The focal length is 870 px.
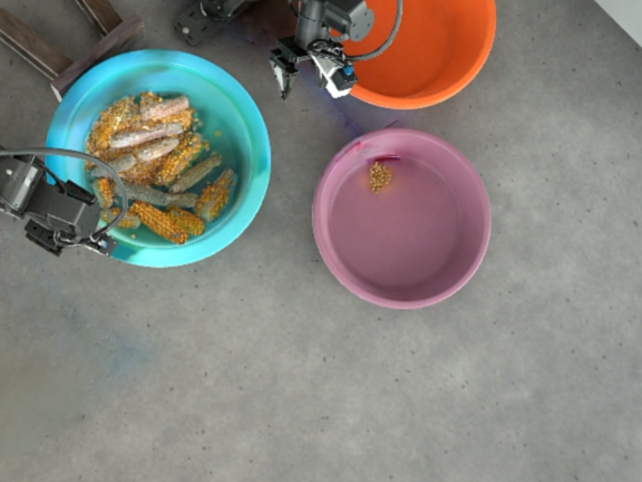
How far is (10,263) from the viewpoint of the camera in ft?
5.631

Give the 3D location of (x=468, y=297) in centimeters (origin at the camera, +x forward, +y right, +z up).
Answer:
(185.5, 31.3, -11.9)

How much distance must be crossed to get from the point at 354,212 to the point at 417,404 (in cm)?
41.8

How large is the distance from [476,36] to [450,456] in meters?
0.875

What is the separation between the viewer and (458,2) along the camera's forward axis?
1.880m

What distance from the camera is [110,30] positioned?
1.696 meters

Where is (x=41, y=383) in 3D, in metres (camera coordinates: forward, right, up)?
(1.698, -0.541, -0.275)

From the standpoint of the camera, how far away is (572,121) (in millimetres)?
1943

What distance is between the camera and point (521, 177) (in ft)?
6.256

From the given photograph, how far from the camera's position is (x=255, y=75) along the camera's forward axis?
1841 mm

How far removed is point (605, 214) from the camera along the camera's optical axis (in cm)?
192.7

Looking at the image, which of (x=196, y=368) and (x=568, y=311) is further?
(x=568, y=311)

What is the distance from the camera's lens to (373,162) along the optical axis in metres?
1.853

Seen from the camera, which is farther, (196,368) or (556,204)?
(556,204)

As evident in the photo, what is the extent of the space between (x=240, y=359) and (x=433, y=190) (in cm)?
54.2

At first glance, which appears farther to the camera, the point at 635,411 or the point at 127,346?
the point at 635,411

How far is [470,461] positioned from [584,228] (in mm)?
562
